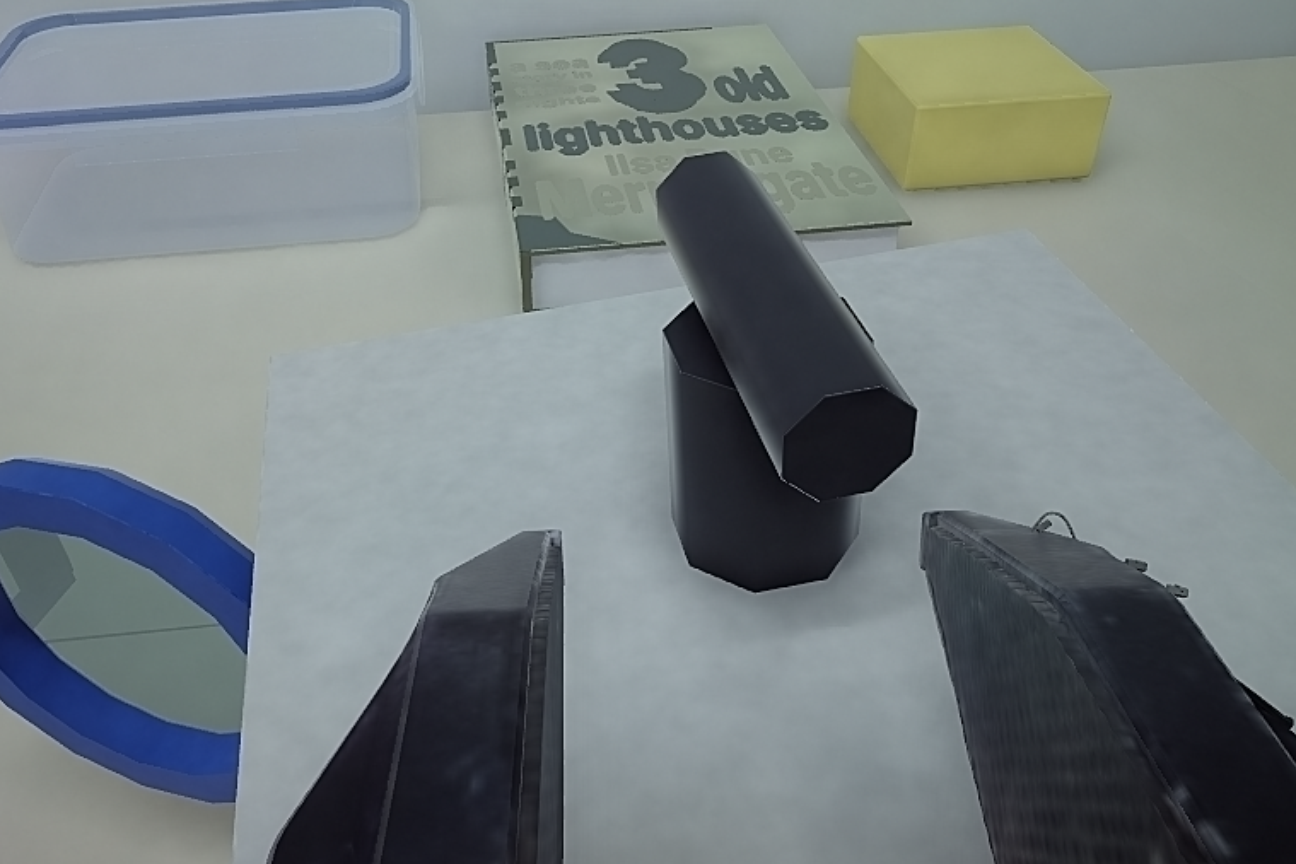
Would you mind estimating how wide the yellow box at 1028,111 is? 133 mm
